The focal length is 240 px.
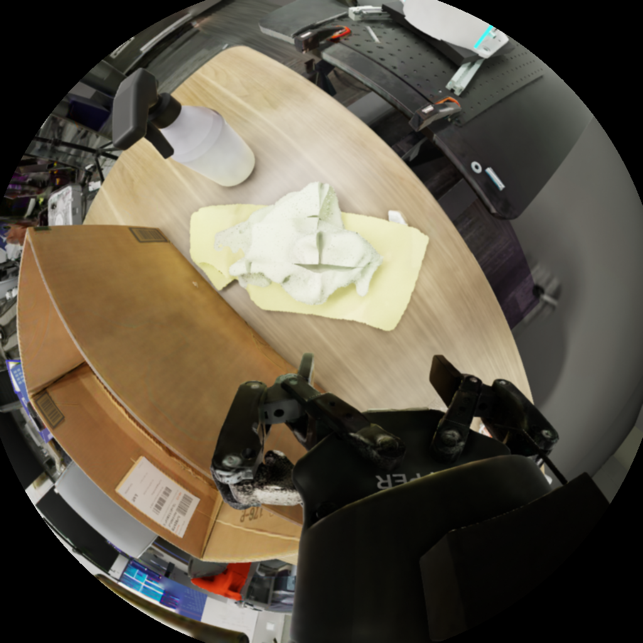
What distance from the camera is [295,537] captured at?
19.4cm

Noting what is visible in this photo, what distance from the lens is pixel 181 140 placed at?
0.16 metres

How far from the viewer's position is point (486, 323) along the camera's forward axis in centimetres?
35.3

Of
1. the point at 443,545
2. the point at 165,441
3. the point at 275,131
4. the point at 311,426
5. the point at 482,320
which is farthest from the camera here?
the point at 482,320

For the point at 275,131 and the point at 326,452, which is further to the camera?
the point at 275,131

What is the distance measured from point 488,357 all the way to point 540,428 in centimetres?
38.3

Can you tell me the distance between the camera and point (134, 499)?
9.53 inches

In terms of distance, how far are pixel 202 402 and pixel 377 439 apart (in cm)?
17.7

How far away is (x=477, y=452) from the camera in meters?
0.07

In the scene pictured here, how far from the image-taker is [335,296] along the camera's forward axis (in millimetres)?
347

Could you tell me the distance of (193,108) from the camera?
0.466 ft

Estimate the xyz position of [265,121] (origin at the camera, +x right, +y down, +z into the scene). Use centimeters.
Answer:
(-9.1, -32.4, 27.7)

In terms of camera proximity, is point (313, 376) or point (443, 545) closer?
point (443, 545)

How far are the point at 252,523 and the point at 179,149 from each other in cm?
51.0

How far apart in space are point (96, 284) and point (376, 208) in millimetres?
368

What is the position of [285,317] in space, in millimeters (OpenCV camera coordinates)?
(-57, -6, 367)

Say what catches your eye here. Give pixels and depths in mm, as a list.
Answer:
- crumpled pale cloth [311,251]: 237 mm
- spray bottle [220,149]: 200 mm

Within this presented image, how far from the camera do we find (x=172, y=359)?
0.19 meters
